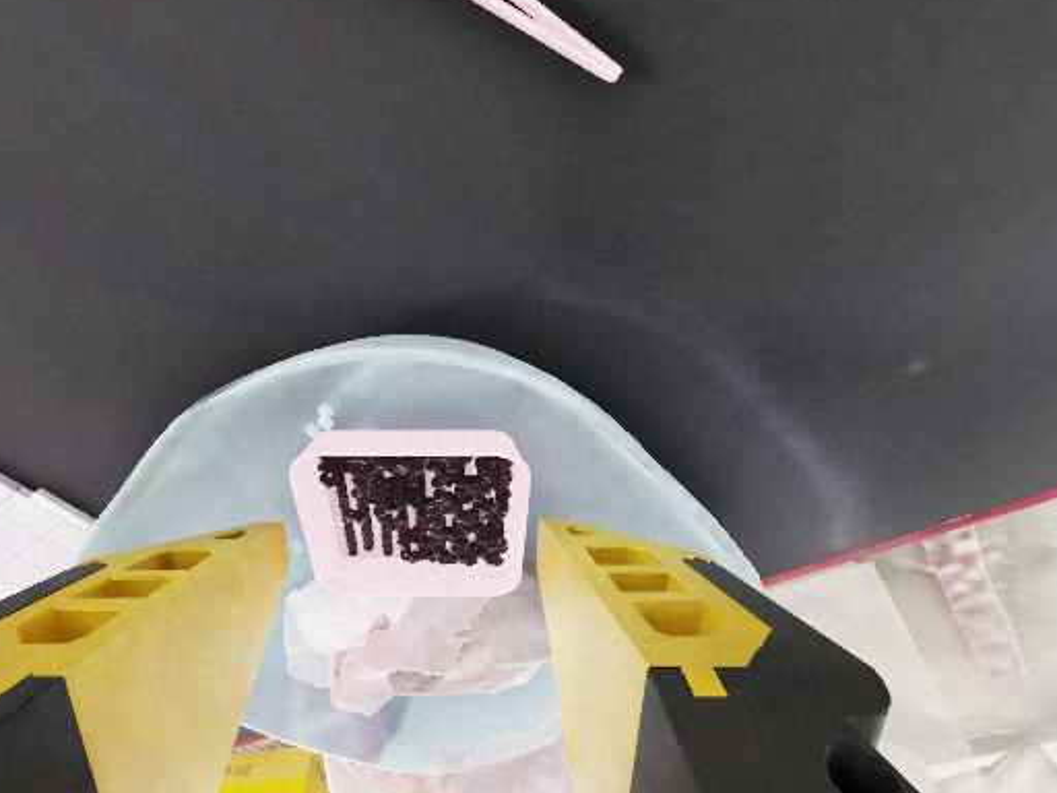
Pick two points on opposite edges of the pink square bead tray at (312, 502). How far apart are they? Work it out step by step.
True size ≈ 5.2 cm
Edge pixels: (299, 514), (526, 514)
Apparent size = 526 − 299 = 227 px
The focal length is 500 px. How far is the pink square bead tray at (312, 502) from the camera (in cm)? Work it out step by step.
Depth = focal length × true size ÷ apparent size = 500 × 5.2 ÷ 227 = 11.5 cm
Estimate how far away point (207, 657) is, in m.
0.084
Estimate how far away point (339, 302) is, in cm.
10.0
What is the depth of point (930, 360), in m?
0.108
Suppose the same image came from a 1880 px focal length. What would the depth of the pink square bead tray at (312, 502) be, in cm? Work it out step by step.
Depth = focal length × true size ÷ apparent size = 1880 × 5.2 ÷ 227 = 43.1 cm
